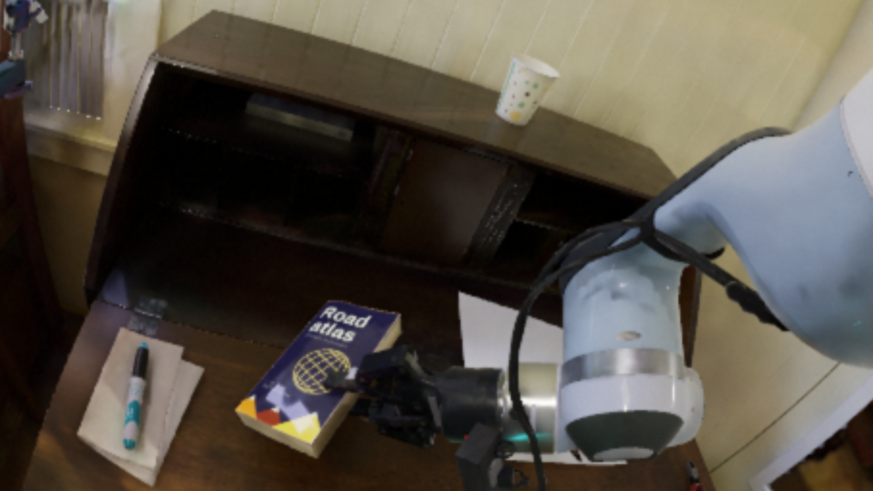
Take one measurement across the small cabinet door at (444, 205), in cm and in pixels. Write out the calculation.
Physical span ≈ 15.1 cm
Edge pixels: (397, 189), (481, 218)
Apparent span = √((481 − 397)² + (218 − 189)²) = 89 px
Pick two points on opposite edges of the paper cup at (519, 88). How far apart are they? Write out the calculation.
Physical span ≈ 6.8 cm
Edge pixels: (505, 84), (543, 97)
Apparent span = √((543 − 505)² + (97 − 84)²) = 40 px
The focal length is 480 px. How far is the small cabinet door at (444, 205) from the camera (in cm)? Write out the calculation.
Depth = focal length × physical span ÷ apparent span = 480 × 15.1 ÷ 89 = 81.4 cm
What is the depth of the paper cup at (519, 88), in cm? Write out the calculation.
Depth = focal length × physical span ÷ apparent span = 480 × 6.8 ÷ 40 = 81.6 cm
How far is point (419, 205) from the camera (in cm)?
77.6
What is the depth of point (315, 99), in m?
0.628
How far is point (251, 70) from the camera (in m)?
0.614
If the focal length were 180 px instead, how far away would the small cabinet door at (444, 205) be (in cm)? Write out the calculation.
Depth = focal length × physical span ÷ apparent span = 180 × 15.1 ÷ 89 = 30.5 cm
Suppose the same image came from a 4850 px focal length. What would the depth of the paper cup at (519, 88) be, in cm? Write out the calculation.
Depth = focal length × physical span ÷ apparent span = 4850 × 6.8 ÷ 40 = 824.5 cm
